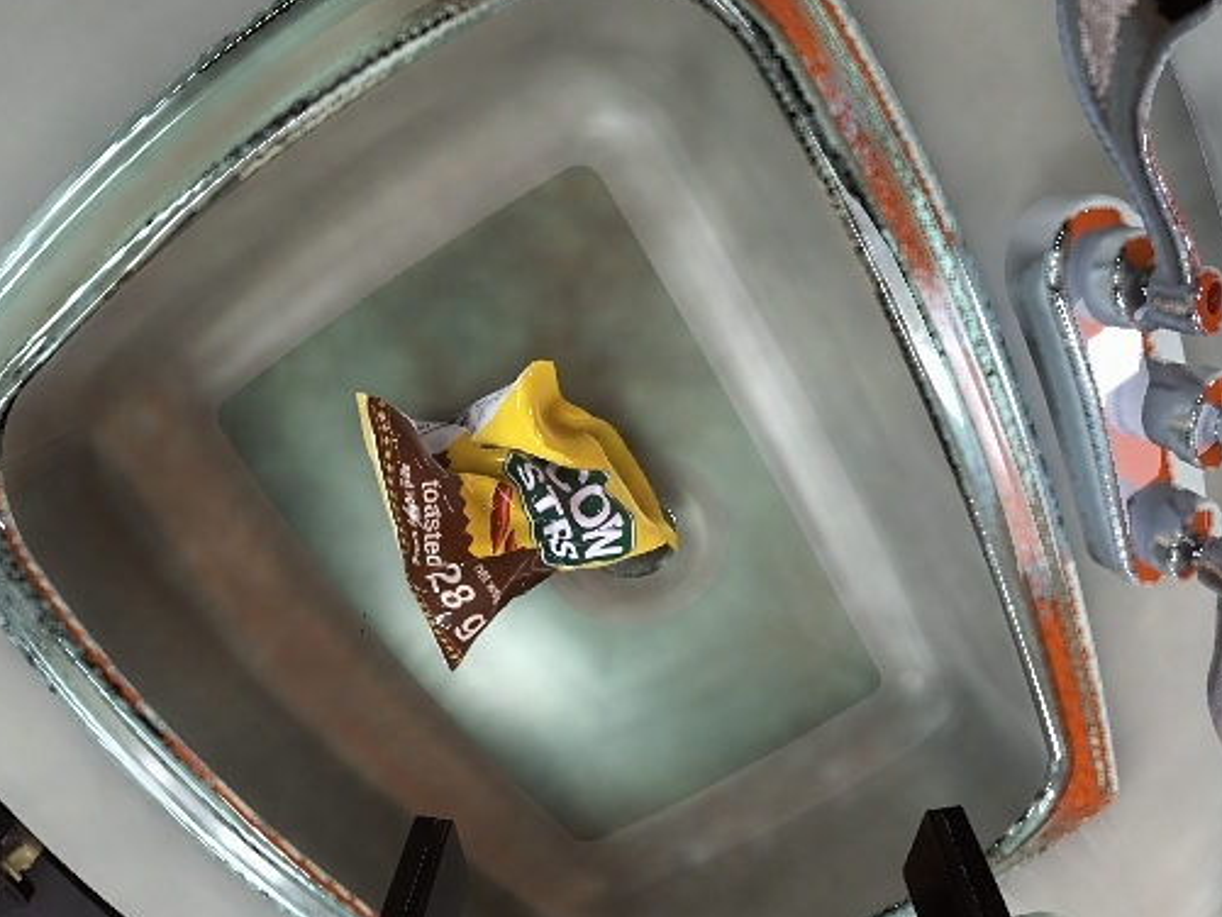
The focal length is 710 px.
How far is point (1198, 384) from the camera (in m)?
0.168
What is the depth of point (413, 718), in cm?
33.2
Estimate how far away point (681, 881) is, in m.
0.357
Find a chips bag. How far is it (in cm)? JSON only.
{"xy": [545, 508], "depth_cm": 25.9}
